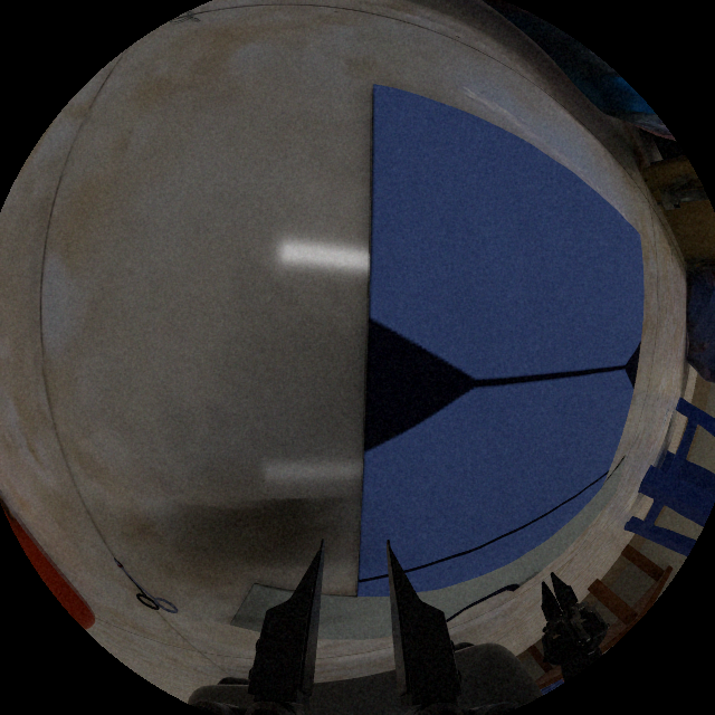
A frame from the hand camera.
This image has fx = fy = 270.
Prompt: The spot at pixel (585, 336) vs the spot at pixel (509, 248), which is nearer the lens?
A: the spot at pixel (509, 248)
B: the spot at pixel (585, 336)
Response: A

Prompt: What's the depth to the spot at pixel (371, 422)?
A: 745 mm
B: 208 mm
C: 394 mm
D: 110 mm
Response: D

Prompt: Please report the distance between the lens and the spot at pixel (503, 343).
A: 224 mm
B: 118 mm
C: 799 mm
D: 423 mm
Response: B

